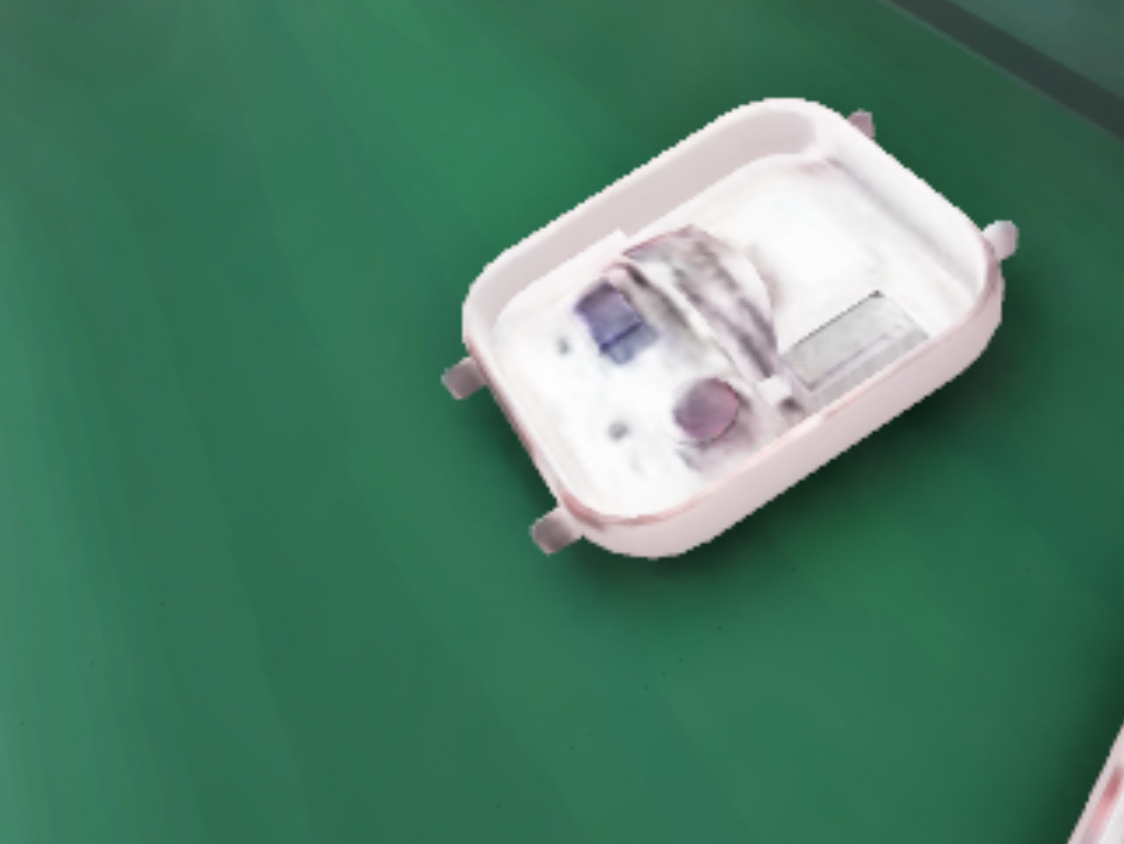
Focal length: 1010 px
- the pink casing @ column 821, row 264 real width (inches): 1.8
